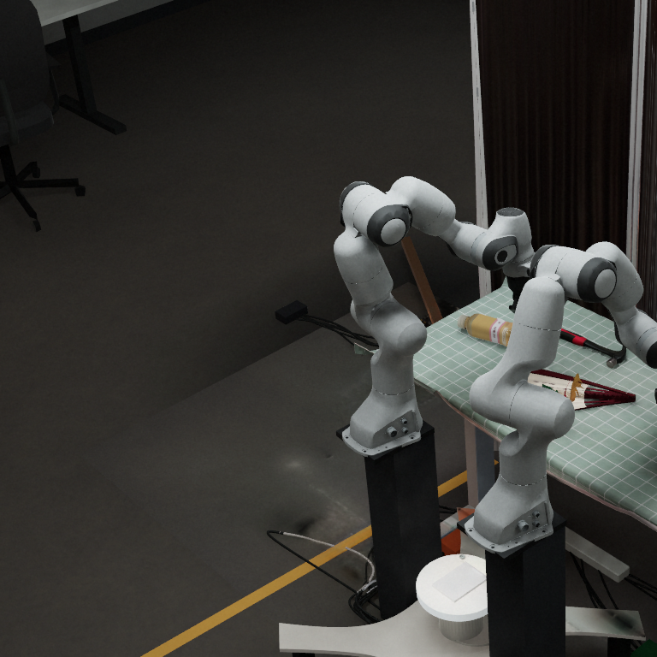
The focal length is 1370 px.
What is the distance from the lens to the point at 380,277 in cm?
335.3

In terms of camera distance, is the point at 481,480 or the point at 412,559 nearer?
the point at 412,559

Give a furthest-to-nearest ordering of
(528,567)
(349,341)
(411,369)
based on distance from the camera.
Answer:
1. (349,341)
2. (411,369)
3. (528,567)

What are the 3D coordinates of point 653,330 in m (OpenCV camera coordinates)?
(0.800, 0.005, 3.363)

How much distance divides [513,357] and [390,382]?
1.715ft

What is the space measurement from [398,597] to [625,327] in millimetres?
1086

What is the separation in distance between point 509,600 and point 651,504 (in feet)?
1.40

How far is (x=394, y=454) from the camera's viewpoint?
362.2cm

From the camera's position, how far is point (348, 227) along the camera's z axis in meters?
3.33

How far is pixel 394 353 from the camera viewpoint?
11.305ft

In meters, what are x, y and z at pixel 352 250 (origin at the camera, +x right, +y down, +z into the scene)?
(0.059, -0.189, 3.291)

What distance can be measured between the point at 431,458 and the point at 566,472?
406 mm

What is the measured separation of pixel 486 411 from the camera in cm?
315.1

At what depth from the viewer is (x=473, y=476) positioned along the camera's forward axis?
4.35 metres

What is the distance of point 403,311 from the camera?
135.34 inches

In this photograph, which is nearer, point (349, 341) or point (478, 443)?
point (478, 443)

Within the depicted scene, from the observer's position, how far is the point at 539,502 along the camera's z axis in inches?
127.38
